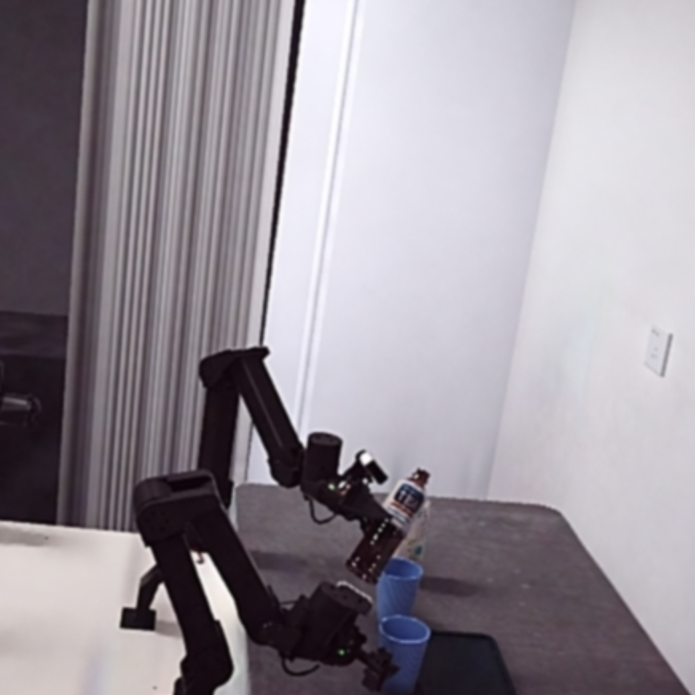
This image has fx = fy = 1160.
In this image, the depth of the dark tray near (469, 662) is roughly 6.7ft.
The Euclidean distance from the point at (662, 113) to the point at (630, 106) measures 0.6ft.
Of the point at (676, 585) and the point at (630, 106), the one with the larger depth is the point at (630, 106).
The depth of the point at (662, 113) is 7.8ft.
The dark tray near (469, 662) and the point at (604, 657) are 0.9ft apart.
